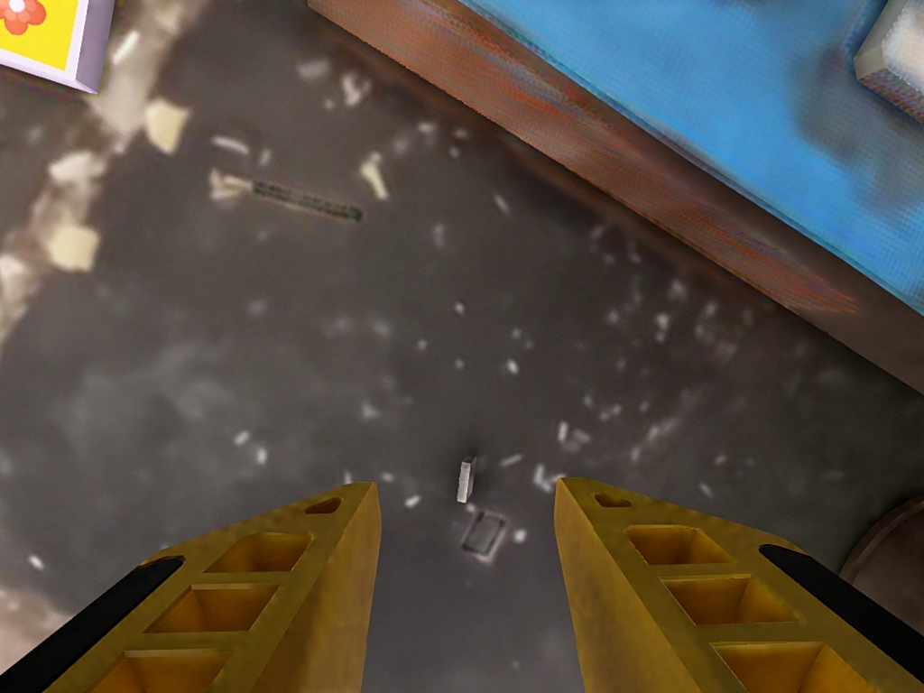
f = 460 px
Operator: How much further along its pointing direction must the tool tip go to reach the level of the point at column 879, row 305? Use cm. Answer in JSON.
Robot: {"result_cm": 4.0}
Operator: How much further along its pointing direction must the tool tip go to reach the level of the point at column 667, row 217? Use cm. Answer in JSON.
Robot: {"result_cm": 6.9}
Operator: How much further along its pointing direction must the tool tip go to reach the level of the point at column 89, row 84? Use cm. Answer in JSON.
Robot: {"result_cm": 8.3}
